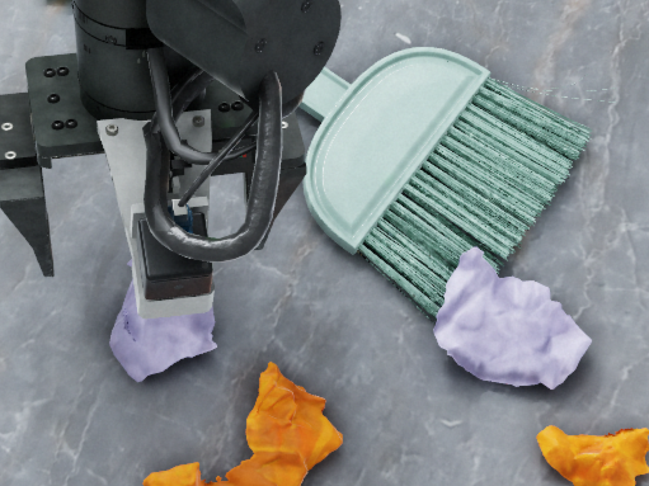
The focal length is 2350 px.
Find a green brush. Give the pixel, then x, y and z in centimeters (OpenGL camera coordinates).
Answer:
[401,98], at (3.9, 7.4, -120.2)

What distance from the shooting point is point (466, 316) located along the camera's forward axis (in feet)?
3.776

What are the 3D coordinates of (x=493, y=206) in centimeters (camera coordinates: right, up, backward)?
(8.5, 1.8, -118.4)

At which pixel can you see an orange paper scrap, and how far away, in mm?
(271, 479), 1118 mm

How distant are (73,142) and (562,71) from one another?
0.994 ft

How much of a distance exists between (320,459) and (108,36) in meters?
0.246

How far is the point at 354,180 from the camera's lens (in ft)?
3.882

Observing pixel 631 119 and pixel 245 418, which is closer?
pixel 245 418

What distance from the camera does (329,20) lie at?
0.970m

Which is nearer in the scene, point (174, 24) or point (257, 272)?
point (174, 24)

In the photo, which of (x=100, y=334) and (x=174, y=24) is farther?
(x=100, y=334)

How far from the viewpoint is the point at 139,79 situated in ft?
3.367

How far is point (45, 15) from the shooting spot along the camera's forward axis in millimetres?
1216

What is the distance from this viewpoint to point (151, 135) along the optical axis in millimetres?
1008

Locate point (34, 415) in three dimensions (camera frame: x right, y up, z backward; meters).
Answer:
(-0.140, -0.084, -1.137)

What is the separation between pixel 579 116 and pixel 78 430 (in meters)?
0.306

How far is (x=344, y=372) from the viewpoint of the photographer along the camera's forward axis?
115.7cm

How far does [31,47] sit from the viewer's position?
1.209 m

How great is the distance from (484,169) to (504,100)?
1.52 inches
